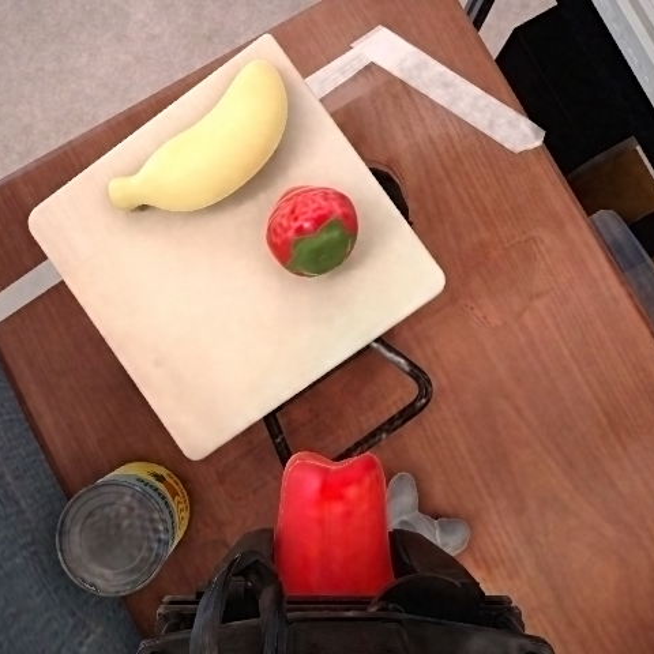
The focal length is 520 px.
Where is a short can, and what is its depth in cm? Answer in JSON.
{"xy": [146, 499], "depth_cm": 29.5}
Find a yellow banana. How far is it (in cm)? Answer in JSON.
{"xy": [248, 121], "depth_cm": 22.1}
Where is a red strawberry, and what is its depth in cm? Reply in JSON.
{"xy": [305, 236], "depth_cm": 21.2}
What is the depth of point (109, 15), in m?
1.051
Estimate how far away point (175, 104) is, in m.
0.253
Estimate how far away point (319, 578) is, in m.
0.163
